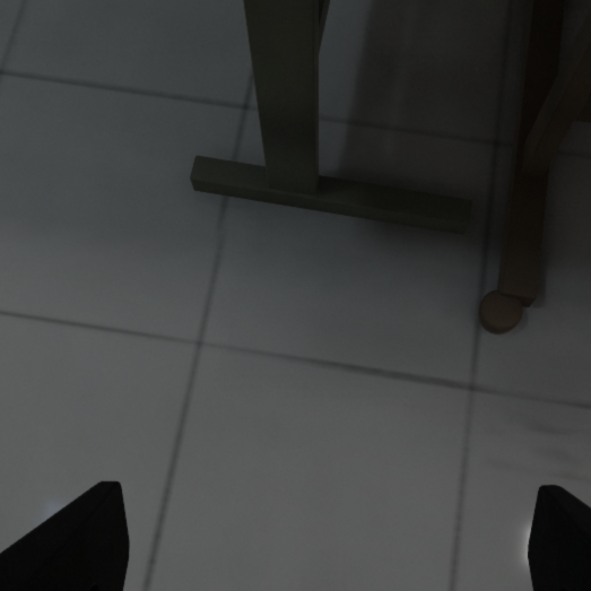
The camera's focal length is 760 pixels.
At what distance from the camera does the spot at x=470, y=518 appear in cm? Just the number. 97.9
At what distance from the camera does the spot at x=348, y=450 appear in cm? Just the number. 101.5
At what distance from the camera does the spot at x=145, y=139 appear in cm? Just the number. 118.6
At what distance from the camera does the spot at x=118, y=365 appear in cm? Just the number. 106.5
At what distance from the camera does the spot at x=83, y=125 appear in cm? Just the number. 119.7
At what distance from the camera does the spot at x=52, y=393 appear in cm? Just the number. 105.4
